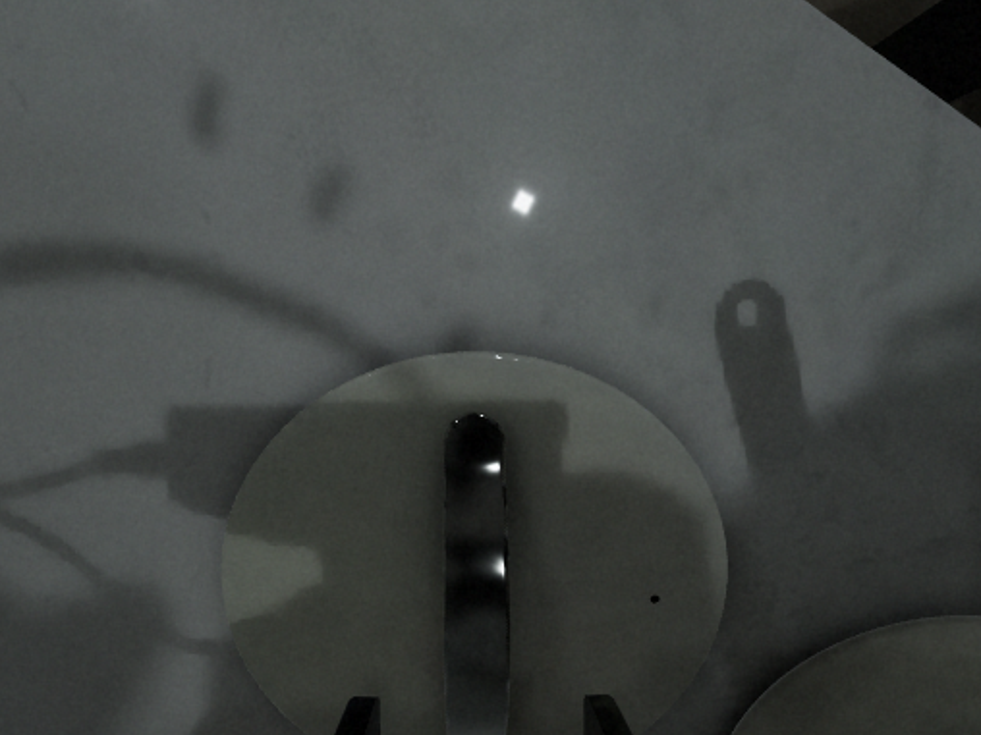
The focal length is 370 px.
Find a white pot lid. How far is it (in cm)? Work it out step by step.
Position in the image: (560, 550)
Endpoints: (222, 569), (727, 569)
Span in the image = 727 − 222 = 505 px
Actual span ≈ 19.8 cm
Depth = focal length × actual span / span in the image = 370 × 19.8 / 505 = 14.5 cm
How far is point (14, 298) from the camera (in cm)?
13.6
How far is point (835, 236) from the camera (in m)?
0.132
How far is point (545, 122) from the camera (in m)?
0.123
